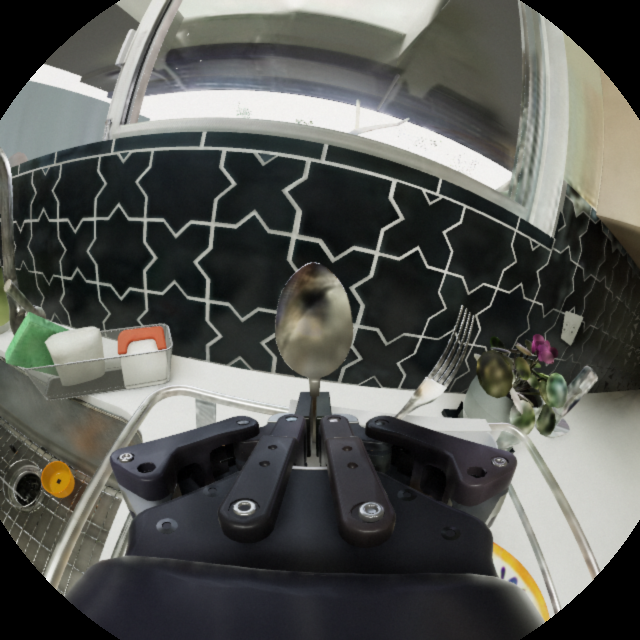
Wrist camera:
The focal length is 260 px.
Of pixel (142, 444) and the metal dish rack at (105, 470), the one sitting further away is the metal dish rack at (105, 470).
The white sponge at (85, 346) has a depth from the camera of two hundred fifteen millimetres.
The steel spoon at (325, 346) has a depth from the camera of one hundred thirty-four millimetres.
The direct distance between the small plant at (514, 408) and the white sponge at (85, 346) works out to five hundred fifteen millimetres.
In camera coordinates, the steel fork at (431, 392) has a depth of one hundred forty-five millimetres.
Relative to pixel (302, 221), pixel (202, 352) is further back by seventy-five millimetres.
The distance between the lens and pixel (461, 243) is three hundred sixteen millimetres.
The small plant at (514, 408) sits two hundred forty millimetres from the camera.
